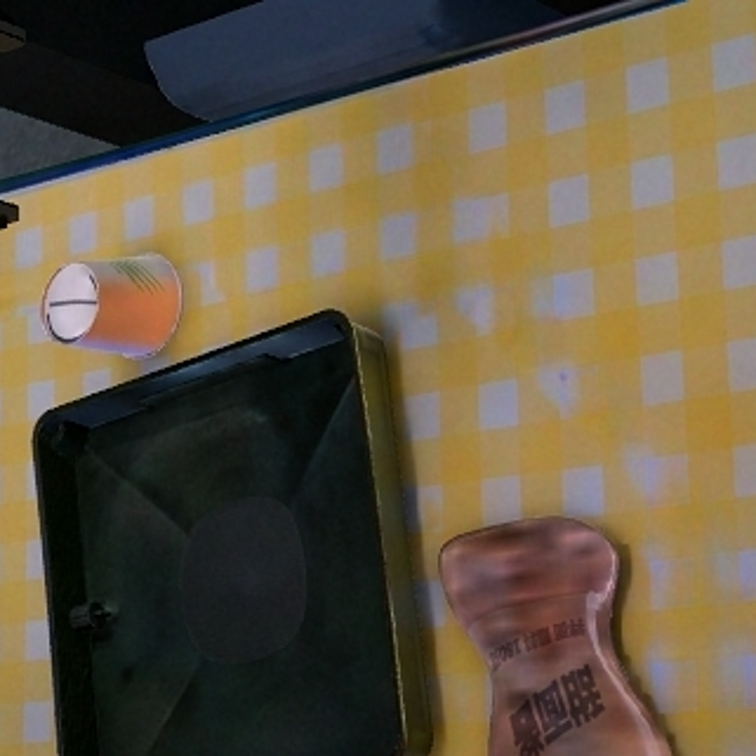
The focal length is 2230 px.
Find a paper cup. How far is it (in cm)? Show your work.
Location: (100, 302)
Opposite edges: (40, 306), (183, 306)
Size in the image = 183 - 40 = 143 px
Physical size ≈ 9.3 cm
Depth = focal length * physical size / size in the image = 2230 * 9.3 / 143 = 145.0 cm
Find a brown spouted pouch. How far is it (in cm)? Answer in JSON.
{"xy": [554, 589], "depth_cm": 122.0}
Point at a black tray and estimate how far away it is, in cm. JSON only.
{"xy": [177, 674], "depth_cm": 141.2}
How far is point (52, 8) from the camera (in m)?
1.78
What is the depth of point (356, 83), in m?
1.38
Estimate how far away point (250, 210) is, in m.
1.43
